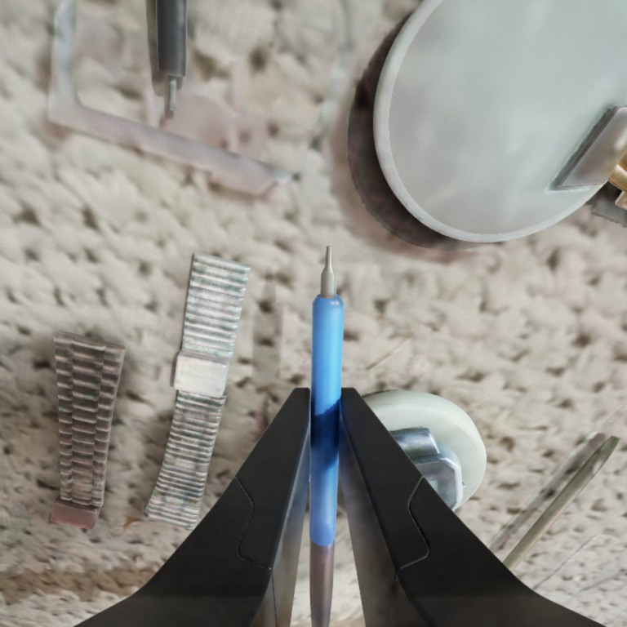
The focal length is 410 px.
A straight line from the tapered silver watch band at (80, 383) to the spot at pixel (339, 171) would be 4.0 inches long.
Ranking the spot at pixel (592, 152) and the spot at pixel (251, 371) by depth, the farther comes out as the spot at pixel (251, 371).
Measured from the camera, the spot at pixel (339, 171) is 3.9 inches away.
